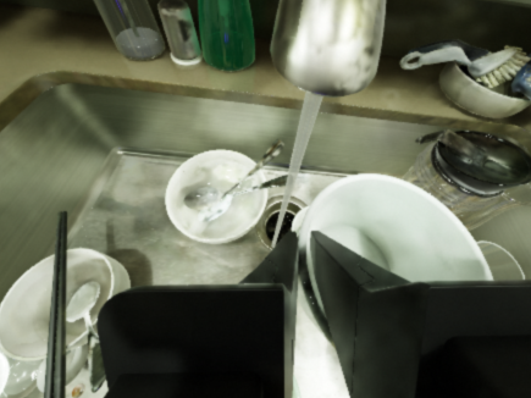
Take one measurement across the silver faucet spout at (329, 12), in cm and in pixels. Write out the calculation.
Physical size ≈ 4.4 cm
Opposite edges: (278, 6), (384, 20)
Size in pixels = sqrt((384 - 278)^2 + (20 - 6)^2) = 107 px
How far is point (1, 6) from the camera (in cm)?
34.9
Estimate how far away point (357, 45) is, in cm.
7.9
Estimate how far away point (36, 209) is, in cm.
29.2
